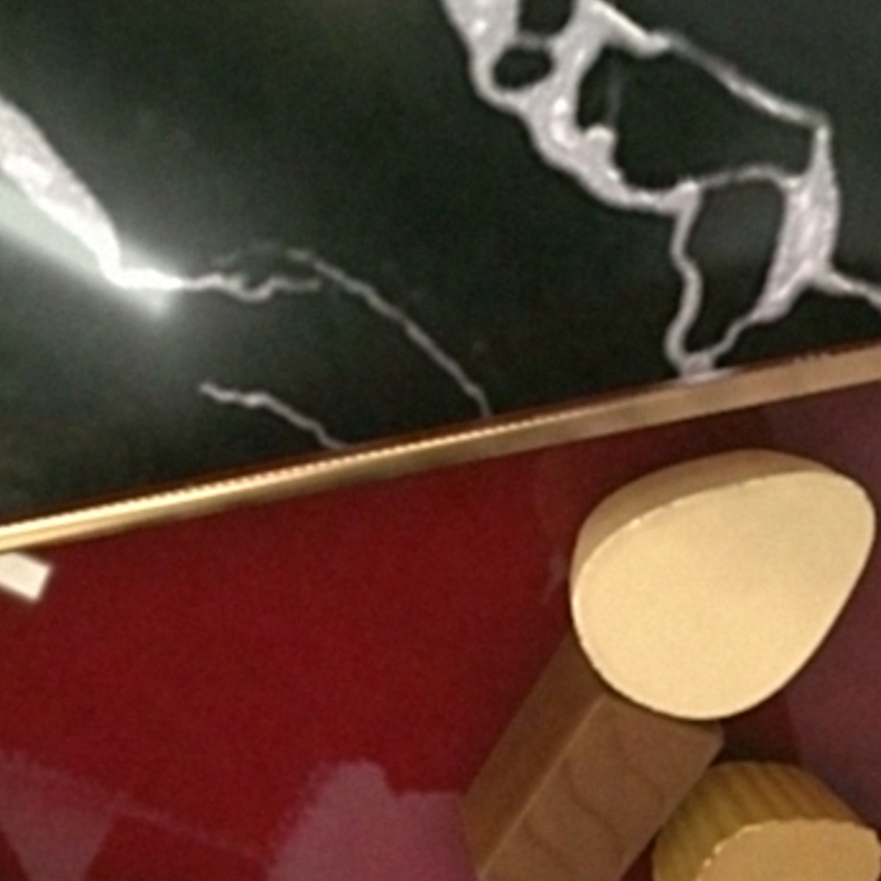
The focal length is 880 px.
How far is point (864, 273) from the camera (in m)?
0.10
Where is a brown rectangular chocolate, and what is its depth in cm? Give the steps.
Pixel: (556, 754)
Endpoints: (501, 736), (653, 834)
Size in the image = √((653 − 501)² + (834 − 736)²) = 181 px
Real size ≈ 2.3 cm
Depth = focal length × real size / size in the image = 880 × 2.3 / 181 = 11.2 cm
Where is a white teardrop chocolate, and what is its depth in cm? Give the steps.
Pixel: (673, 566)
Endpoints: (644, 703), (770, 450)
Size in the image = √((770 − 644)² + (703 − 450)²) = 283 px
Real size ≈ 3.1 cm
Depth = focal length × real size / size in the image = 880 × 3.1 / 283 = 9.6 cm
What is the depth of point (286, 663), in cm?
11.5
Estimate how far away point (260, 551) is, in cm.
10.8
